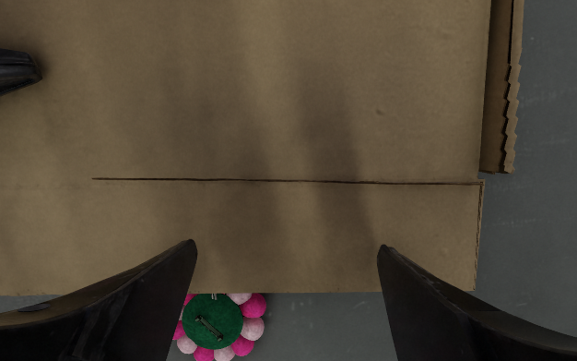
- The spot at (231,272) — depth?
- Maybe 0.168 m.
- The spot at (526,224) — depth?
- Maybe 0.219 m.
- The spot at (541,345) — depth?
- Maybe 0.059 m.
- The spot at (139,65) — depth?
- Maybe 0.150 m.
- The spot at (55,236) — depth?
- Maybe 0.165 m.
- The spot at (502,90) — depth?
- Maybe 0.143 m.
